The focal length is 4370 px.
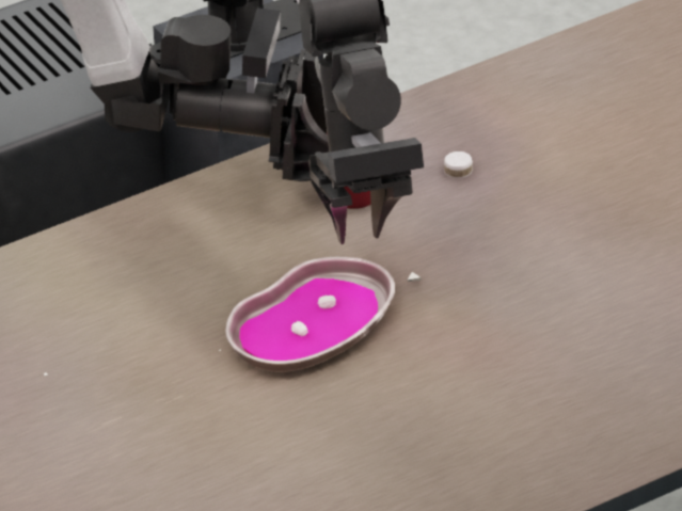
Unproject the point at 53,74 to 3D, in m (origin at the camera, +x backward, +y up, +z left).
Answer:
(-5.026, 0.209, 0.330)

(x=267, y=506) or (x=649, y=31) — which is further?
(x=649, y=31)

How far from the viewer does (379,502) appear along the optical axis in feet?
13.968

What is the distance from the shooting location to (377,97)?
431.8 centimetres

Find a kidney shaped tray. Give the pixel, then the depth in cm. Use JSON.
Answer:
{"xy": [376, 273], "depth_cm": 453.4}

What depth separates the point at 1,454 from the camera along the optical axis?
4334 mm

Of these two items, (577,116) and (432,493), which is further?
(577,116)

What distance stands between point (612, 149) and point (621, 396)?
1.392 feet

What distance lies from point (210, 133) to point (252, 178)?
8.63 inches

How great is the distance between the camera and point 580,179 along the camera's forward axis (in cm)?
467.6

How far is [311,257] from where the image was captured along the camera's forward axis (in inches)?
180.30

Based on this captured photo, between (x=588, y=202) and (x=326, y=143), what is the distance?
292mm

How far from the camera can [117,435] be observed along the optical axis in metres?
4.353

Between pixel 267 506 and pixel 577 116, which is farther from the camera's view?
pixel 577 116

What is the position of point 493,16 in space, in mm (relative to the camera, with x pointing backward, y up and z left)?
(-6260, 342, -218)

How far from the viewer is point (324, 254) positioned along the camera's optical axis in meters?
4.583

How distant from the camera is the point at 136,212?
4.653 meters

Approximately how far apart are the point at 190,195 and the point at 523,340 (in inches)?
17.21
